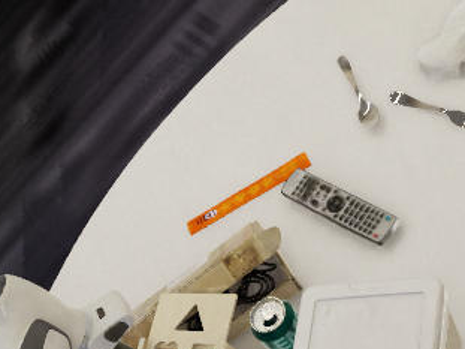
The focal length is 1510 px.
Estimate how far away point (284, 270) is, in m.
2.188
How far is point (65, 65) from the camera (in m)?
3.790
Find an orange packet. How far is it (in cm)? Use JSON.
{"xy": [223, 210], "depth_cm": 234.5}
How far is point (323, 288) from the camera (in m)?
2.042
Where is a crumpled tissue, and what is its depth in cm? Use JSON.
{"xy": [455, 32], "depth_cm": 225.5}
